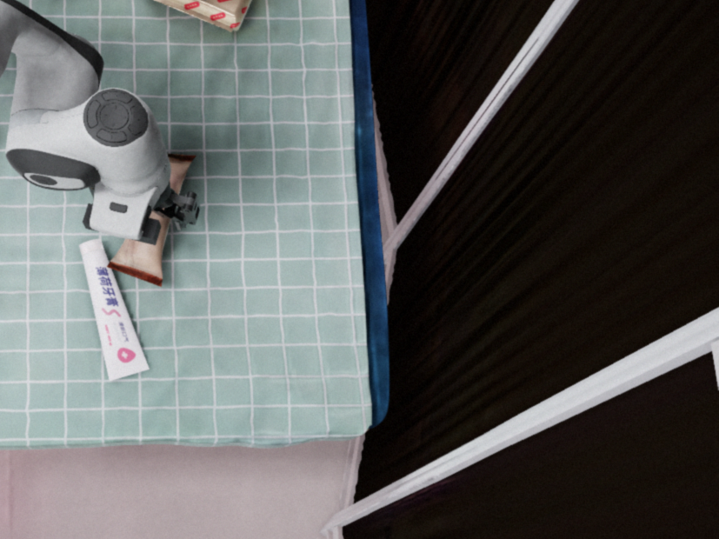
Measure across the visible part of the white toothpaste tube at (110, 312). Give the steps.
Actual size ≈ 17.0 cm
Endpoints: (92, 251), (129, 375)
Size in pixels = √((129 − 92)² + (375 − 251)²) = 129 px
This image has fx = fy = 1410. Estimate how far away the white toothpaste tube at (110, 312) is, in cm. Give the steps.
Depth = focal length × actual size / size in pixels = 1410 × 17.0 / 129 = 185.8 cm
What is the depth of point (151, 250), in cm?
185.9
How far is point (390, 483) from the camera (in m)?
2.104
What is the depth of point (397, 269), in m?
2.481
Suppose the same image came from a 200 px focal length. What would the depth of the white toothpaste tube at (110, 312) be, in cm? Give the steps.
Depth = focal length × actual size / size in pixels = 200 × 17.0 / 129 = 26.4 cm
